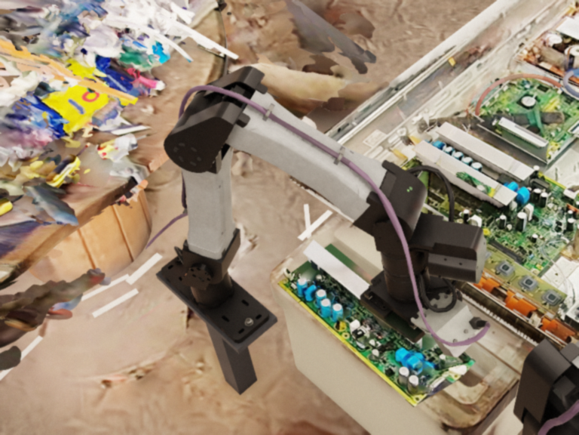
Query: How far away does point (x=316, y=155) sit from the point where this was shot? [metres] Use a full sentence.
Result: Point (x=316, y=155) lies at roughly 0.92m from the camera.
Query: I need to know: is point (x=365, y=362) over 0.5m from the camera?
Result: yes
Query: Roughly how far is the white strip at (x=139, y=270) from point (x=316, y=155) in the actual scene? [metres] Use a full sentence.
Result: Measured point to point, the white strip at (x=139, y=270) and point (x=316, y=155) are 0.86m apart.
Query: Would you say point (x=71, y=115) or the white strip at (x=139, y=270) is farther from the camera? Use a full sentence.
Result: Given point (x=71, y=115) and the white strip at (x=139, y=270), the farther one from the lens is the white strip at (x=139, y=270).
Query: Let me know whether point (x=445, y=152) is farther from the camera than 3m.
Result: no
